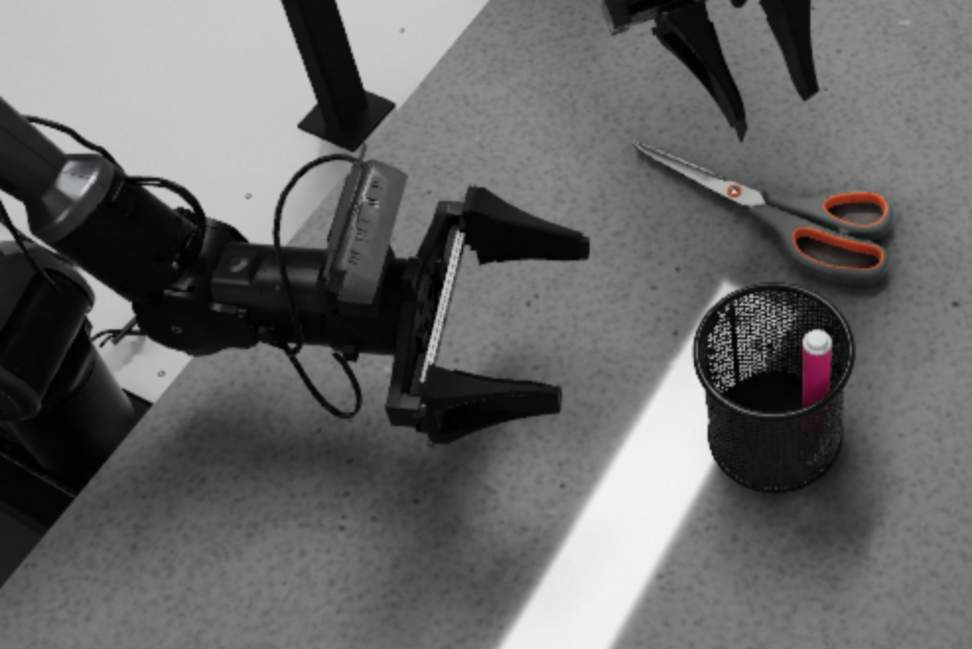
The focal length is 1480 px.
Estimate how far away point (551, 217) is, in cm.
103.8
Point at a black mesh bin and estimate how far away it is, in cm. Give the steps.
Position in the image: (773, 429)
Endpoints: (773, 282), (773, 492)
Span in pixels = 492 - 282 = 210 px
Actual span ~ 13.0 cm
Distance from the camera = focal length * actual span / span in pixels = 1480 * 13.0 / 210 = 91.6 cm
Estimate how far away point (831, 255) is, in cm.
100.7
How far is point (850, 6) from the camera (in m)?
1.149
